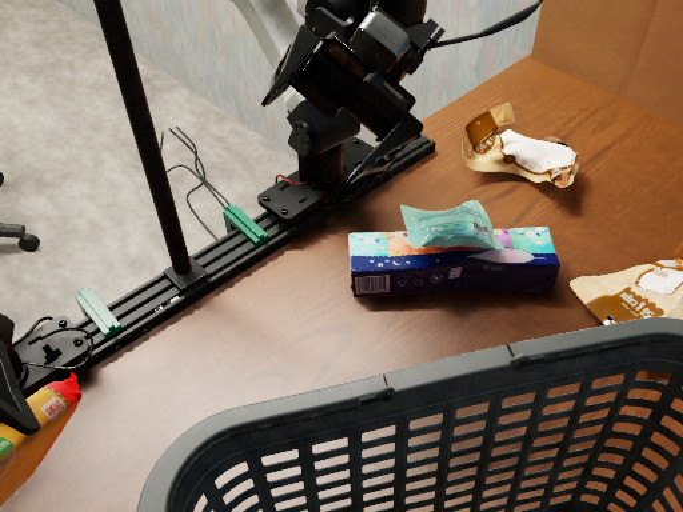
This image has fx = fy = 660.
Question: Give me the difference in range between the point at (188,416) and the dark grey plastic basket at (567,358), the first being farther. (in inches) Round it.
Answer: Roughly 11 inches.

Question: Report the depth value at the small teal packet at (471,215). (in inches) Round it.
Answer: Roughly 32 inches.

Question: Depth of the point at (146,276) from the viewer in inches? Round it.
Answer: Roughly 75 inches.

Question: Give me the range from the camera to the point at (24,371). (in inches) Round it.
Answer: Roughly 29 inches.

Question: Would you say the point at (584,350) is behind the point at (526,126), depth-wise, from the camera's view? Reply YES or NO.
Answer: NO.

